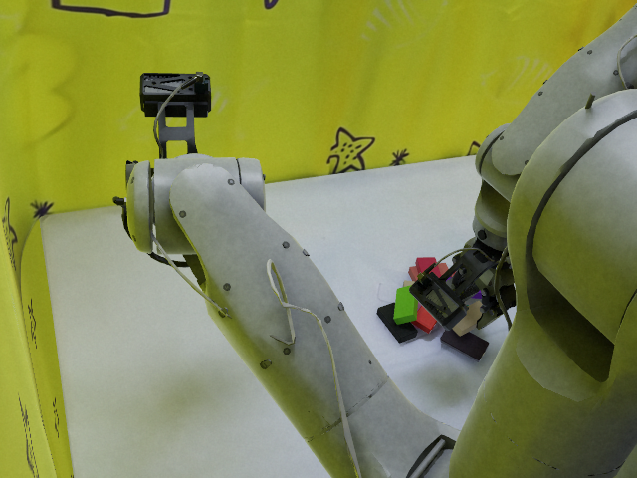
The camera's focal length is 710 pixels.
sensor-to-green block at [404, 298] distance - 99.4 centimeters.
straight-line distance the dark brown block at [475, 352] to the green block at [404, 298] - 12.0 centimeters.
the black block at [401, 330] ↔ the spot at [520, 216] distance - 62.5 centimeters.
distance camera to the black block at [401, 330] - 97.5 centimeters.
